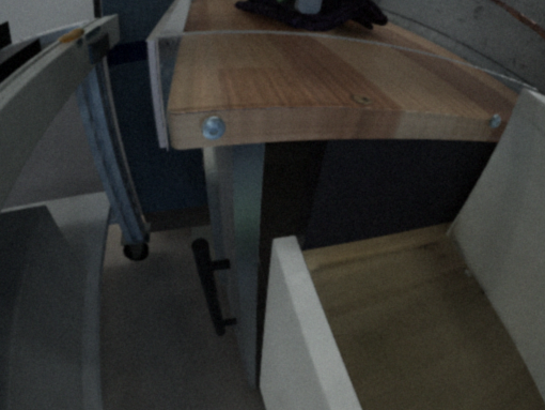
- What distance is point x=302, y=206 from the camera at? Measure in mm. Reply in plain English.
- The scene depth at point x=302, y=206 is 132 millimeters.
- Find the distance between point x=134, y=401 and the camera. Measure in mm. Reply in plain English.
- The camera sees point x=134, y=401 at a depth of 407 millimeters.
- How much distance separates the camera from point x=296, y=142? Measure in mm. Reply in plain English.
- Point x=296, y=142 appears at a camera distance of 514 millimeters.
